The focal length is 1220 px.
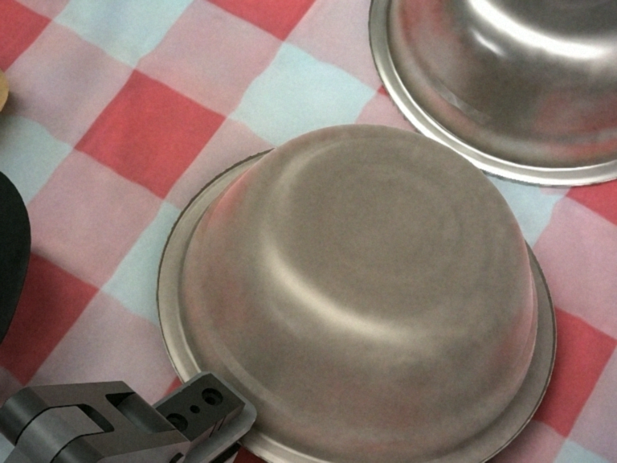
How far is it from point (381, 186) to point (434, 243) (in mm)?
25

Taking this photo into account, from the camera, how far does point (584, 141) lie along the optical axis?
433mm

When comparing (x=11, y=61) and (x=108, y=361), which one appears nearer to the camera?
(x=108, y=361)

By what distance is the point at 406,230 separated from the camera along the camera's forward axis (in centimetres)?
36.7

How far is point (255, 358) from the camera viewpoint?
0.359 metres

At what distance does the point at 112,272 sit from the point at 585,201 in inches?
6.67

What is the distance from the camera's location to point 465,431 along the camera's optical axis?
0.371 meters

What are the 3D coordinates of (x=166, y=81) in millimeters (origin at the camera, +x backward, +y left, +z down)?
(-454, 53, -56)

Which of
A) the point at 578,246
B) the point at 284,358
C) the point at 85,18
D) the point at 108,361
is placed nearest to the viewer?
the point at 284,358

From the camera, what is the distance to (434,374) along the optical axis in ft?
1.153

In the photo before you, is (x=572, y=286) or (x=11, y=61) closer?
(x=572, y=286)

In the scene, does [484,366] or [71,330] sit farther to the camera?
[71,330]

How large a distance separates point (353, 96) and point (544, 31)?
0.250 ft

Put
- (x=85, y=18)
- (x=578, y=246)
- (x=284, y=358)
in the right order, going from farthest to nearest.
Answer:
(x=85, y=18) > (x=578, y=246) > (x=284, y=358)

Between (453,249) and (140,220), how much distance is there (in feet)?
0.393

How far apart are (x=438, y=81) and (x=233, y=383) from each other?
0.142 meters

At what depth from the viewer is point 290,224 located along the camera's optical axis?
0.360 m

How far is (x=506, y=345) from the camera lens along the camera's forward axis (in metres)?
0.366

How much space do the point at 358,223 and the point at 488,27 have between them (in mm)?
99

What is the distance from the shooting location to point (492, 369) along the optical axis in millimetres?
365

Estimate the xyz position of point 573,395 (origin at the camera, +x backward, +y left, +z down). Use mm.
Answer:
(-404, -88, 54)

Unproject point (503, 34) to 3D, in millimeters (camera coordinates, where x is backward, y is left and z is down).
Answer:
(-417, -67, -67)

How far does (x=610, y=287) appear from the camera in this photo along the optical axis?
0.423 meters
